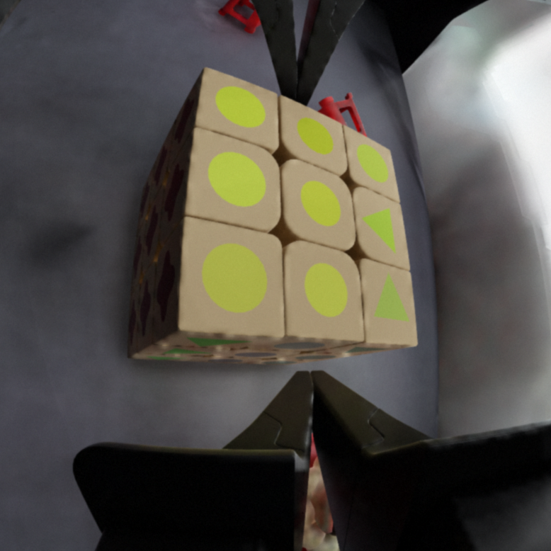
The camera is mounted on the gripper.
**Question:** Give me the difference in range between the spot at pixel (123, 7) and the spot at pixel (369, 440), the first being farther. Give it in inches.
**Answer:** Approximately 5.7 inches

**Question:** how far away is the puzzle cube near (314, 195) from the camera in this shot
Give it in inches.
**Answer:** Approximately 4.4 inches

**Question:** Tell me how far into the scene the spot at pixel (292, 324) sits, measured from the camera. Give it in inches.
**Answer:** Approximately 3.6 inches

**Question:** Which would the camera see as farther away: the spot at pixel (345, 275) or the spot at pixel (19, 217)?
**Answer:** The spot at pixel (19, 217)

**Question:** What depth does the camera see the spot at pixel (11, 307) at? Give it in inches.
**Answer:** Approximately 4.9 inches

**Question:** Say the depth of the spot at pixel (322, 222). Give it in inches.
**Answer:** Approximately 4.3 inches

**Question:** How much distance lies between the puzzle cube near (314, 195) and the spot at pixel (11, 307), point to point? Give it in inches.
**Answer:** Approximately 5.3 inches

